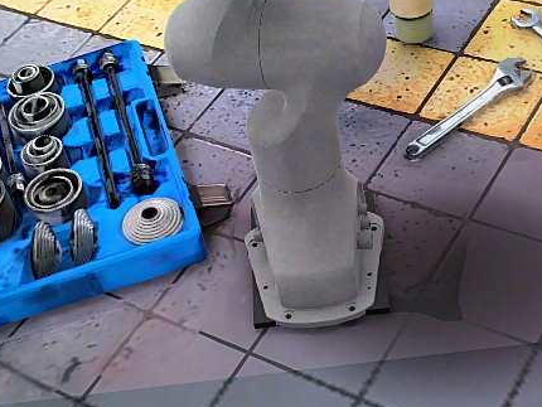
- How far are the greenish-grey cylinder at [415, 27] and the surface at [362, 343] from each other?
- 57 cm
- the camera and the silver adjustable wrench at [497, 88] more than 290 cm apart?
- No
- I'd like to know the distance between the surface at [541, 313] and the silver adjustable wrench at [497, 88].
- 40 cm
- Find the distance between the surface at [430, 51] and the camera.
- 171 cm
- Find the real distance, not the image one, between the surface at [430, 51] and the surface at [409, 314].
- 51 cm
- how much further back is the greenish-grey cylinder at [415, 27] compared to the surface at [409, 314]
- 33 cm
- Can you tell if the surface at [198, 290] is more than 70 cm away from the camera?
- Yes
- How far away from the viewer does the surface at [216, 85] sit?
- 124 cm
